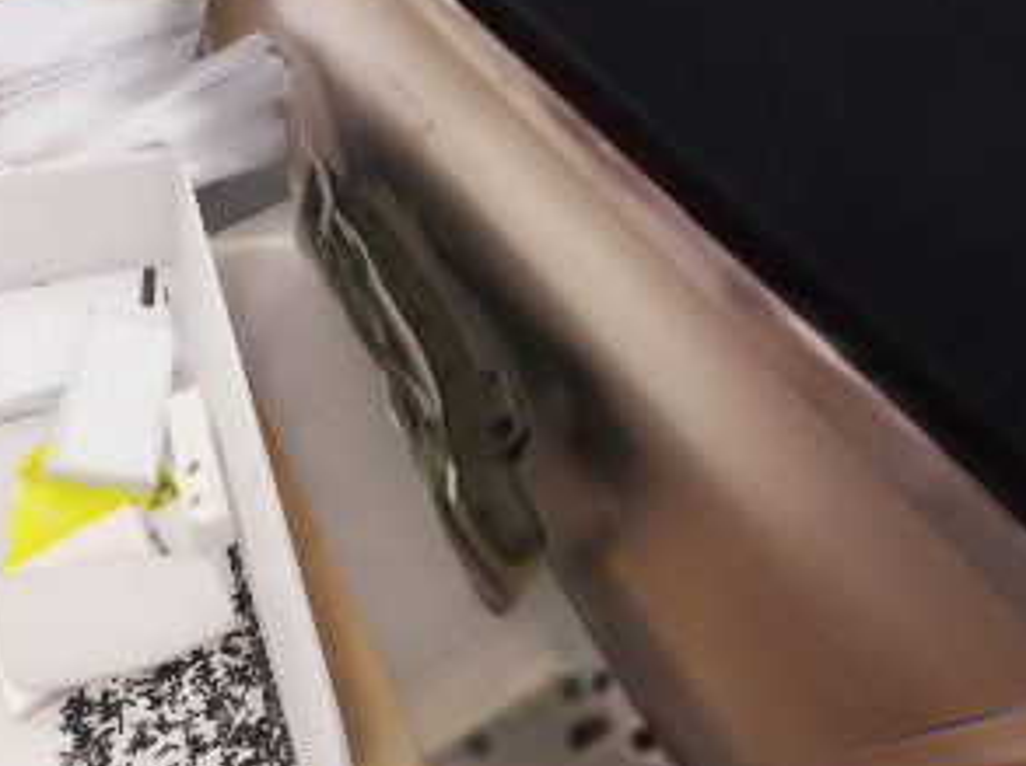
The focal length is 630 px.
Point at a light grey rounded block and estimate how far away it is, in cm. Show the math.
Location: (134, 631)
Opposite edges: (99, 556), (126, 674)
Apparent size = sqrt((126 - 99)**2 + (674 - 556)**2) = 121 px
Real size ~ 5.3 cm
Depth = focal length * real size / apparent size = 630 * 5.3 / 121 = 27.6 cm
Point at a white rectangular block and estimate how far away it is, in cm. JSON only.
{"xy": [8, 348], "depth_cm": 37.5}
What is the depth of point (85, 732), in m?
0.278
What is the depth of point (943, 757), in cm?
20.5
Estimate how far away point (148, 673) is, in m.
0.301
